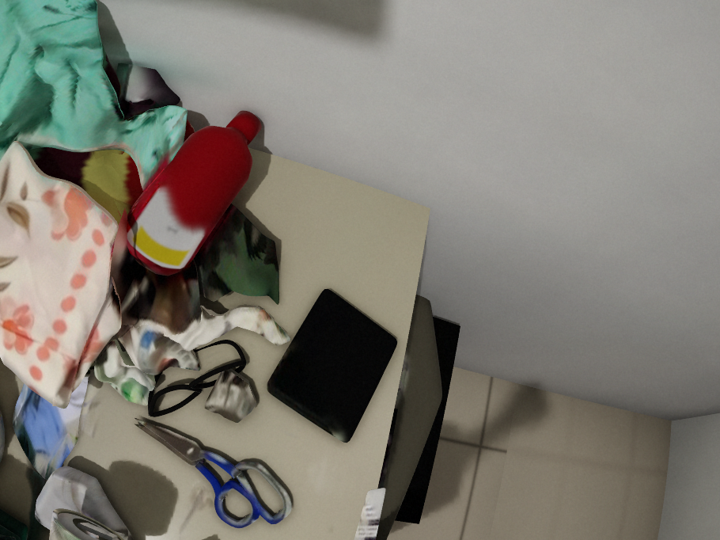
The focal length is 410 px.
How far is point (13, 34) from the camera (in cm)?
23.4
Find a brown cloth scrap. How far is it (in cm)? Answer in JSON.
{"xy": [141, 306], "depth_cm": 39.2}
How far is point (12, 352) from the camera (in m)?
0.297
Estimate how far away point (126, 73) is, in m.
0.399
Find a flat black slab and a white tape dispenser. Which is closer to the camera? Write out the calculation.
Flat black slab: at (335, 357), depth ≈ 46.8 cm
White tape dispenser: at (68, 507), depth ≈ 30.5 cm
Comparison: 30.5 < 46.8
Closer: white tape dispenser
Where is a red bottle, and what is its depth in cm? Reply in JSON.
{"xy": [161, 234], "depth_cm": 37.0}
